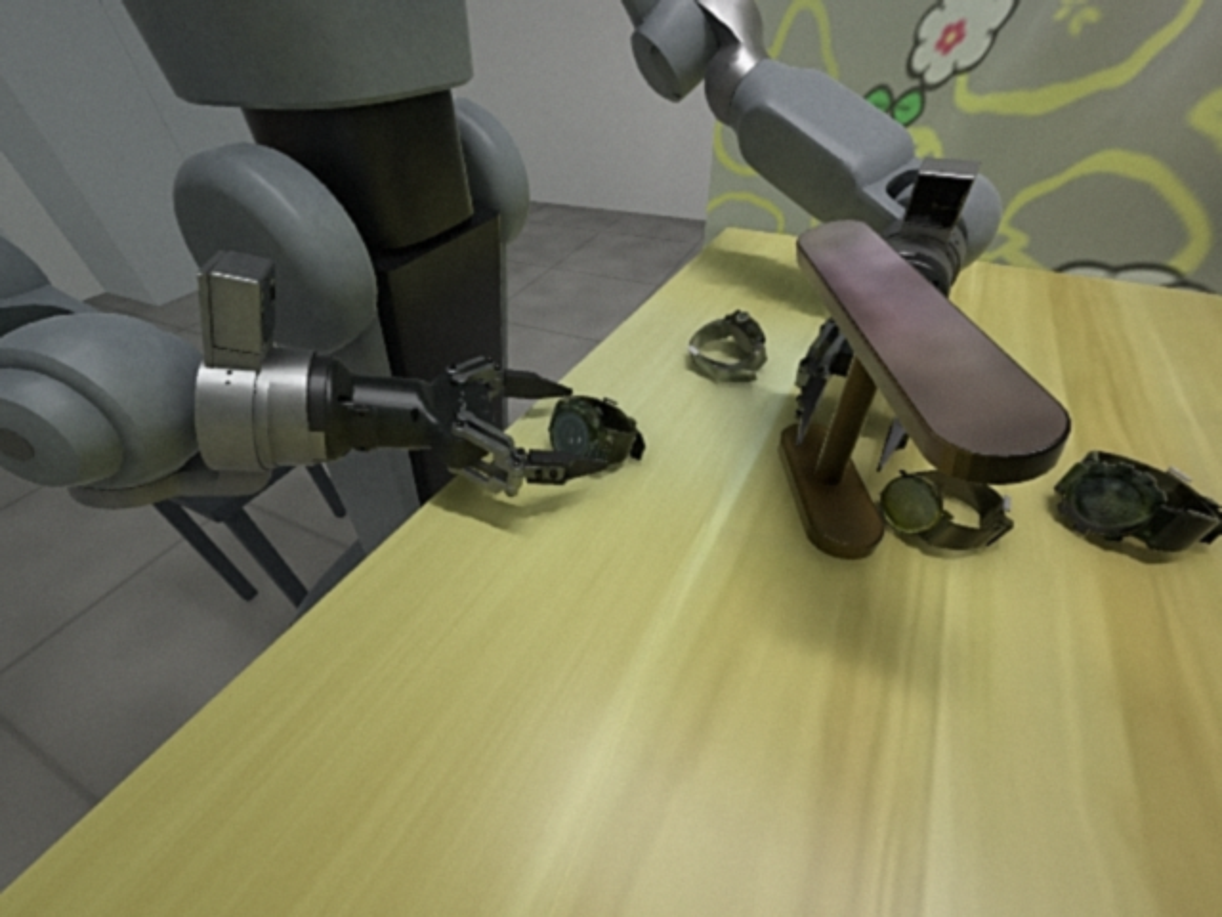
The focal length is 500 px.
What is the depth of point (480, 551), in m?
0.34
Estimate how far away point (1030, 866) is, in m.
0.21
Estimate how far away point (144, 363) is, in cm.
26.2
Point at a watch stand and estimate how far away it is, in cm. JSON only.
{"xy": [896, 318], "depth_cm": 25.5}
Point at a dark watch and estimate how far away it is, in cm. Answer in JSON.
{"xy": [911, 511], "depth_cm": 32.6}
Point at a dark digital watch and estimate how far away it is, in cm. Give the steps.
Location: (621, 438)
Endpoints: (551, 416), (643, 439)
Size in the image = sqrt((643 - 551)**2 + (439 - 416)**2) = 95 px
Actual size ~ 7.3 cm
Depth = focal length * actual size / size in the image = 500 * 7.3 / 95 = 38.4 cm
